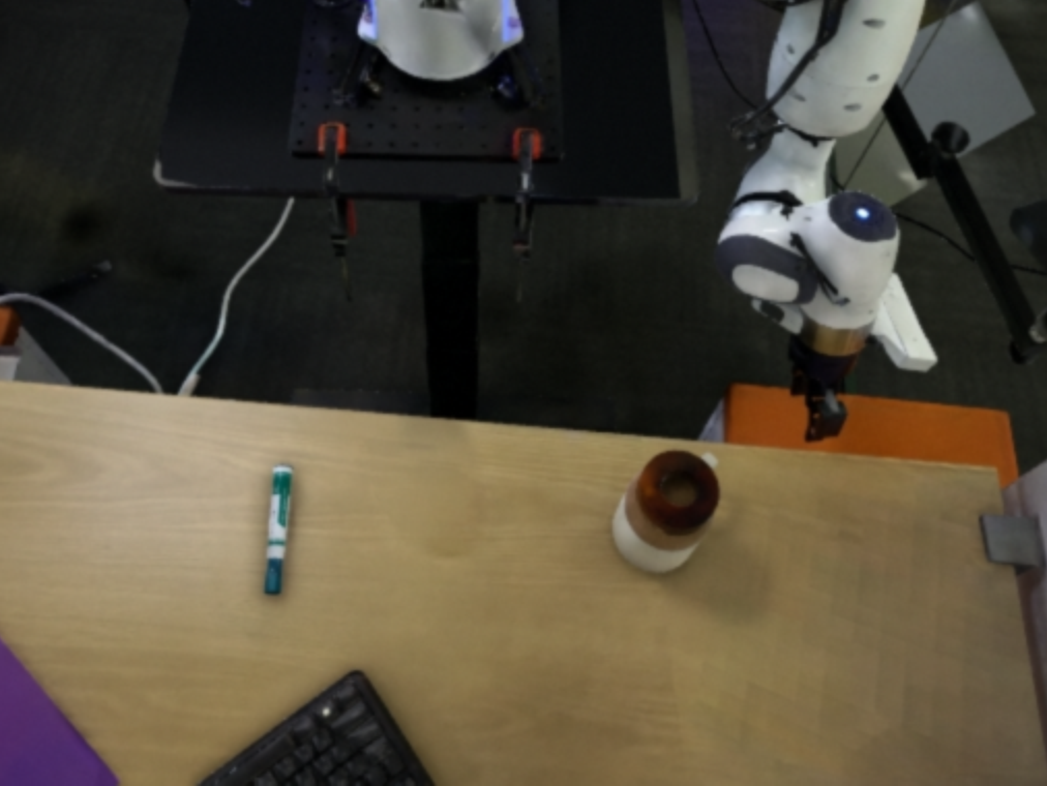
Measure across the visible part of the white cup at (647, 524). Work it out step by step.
True span ~ 8.3 cm
Edge pixels: (618, 505), (691, 552)
Span in pixels = sqrt((691 - 618)**2 + (552 - 505)**2) = 87 px
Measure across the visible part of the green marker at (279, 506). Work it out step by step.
True span ~ 9.4 cm
Edge pixels: (274, 558), (283, 465)
Span in pixels = sqrt((283 - 274)**2 + (558 - 465)**2) = 93 px
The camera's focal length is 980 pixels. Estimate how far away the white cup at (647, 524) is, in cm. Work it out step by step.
Distance from the camera = focal length * true span / span in pixels = 980 * 8.3 / 87 = 93.5 cm
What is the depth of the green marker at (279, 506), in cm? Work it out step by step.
Distance from the camera = focal length * true span / span in pixels = 980 * 9.4 / 93 = 99.1 cm
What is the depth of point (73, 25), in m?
2.333
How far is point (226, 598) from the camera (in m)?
0.975
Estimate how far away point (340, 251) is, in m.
1.116
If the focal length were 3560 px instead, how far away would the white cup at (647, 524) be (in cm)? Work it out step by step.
Distance from the camera = focal length * true span / span in pixels = 3560 * 8.3 / 87 = 339.6 cm
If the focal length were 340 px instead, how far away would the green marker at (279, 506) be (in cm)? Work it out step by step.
Distance from the camera = focal length * true span / span in pixels = 340 * 9.4 / 93 = 34.4 cm
